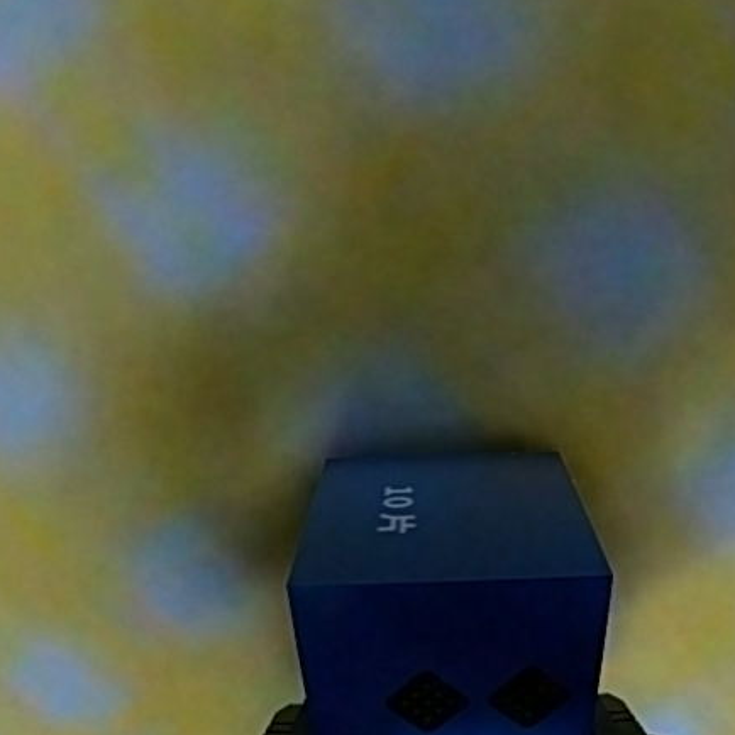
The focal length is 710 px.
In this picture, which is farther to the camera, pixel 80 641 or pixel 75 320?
pixel 80 641

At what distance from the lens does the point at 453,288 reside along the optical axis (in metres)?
0.129

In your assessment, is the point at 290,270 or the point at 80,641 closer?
the point at 290,270

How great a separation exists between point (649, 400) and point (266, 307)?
2.99 inches

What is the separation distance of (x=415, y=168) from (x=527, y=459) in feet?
0.191

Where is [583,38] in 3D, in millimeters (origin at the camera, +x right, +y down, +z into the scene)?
(36, -61, 114)

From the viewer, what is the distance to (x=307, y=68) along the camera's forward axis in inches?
4.73

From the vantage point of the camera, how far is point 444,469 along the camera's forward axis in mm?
129

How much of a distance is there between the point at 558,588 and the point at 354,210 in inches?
2.92

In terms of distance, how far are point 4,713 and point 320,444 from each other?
0.130 m

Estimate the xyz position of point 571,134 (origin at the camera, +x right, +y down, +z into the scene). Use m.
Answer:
(0.035, -0.043, 0.119)

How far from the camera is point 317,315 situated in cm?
13.2

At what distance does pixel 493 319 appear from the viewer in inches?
5.10

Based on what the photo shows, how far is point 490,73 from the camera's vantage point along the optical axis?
0.118 meters

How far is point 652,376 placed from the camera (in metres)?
0.130

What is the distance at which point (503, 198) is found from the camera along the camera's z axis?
0.406ft

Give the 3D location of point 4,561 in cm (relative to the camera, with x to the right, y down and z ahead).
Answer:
(-9.0, 4.3, 15.3)

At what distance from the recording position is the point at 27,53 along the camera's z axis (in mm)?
122

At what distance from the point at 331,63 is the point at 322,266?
1.48 inches

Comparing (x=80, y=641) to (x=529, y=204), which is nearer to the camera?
(x=529, y=204)

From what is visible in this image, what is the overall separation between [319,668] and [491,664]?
0.086 ft
